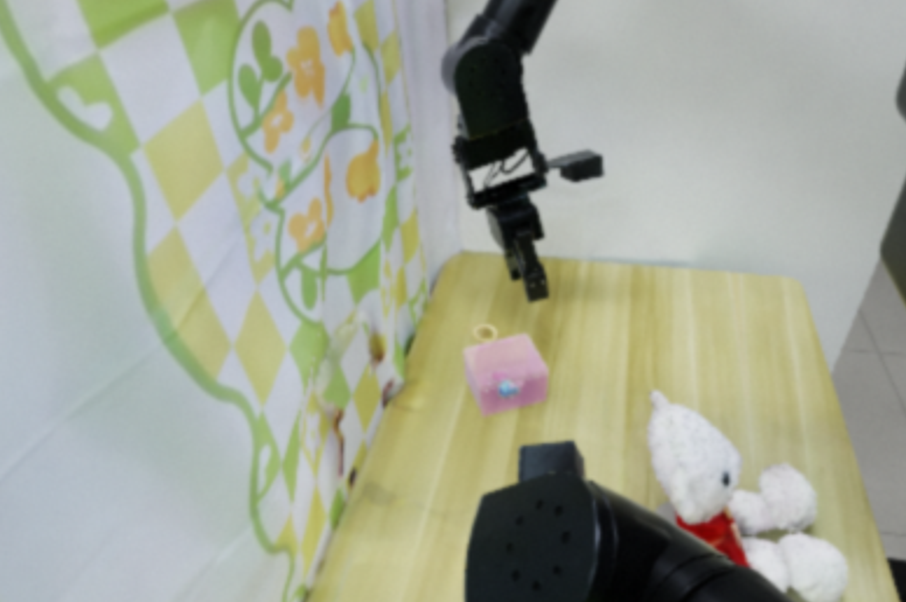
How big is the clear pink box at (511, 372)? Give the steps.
Physical span ≈ 11.8 cm
Opposite edges: (467, 384), (546, 364)
Span in the image = sqrt((546 - 467)^2 + (384 - 364)^2) = 81 px
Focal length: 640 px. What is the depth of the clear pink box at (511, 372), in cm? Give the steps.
Distance = focal length * physical span / span in the image = 640 * 11.8 / 81 = 93.2 cm
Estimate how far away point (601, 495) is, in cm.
30.4
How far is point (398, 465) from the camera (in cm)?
84.0
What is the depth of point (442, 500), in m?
0.791
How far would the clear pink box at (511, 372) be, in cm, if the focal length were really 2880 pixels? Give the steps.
Distance = focal length * physical span / span in the image = 2880 * 11.8 / 81 = 419.6 cm
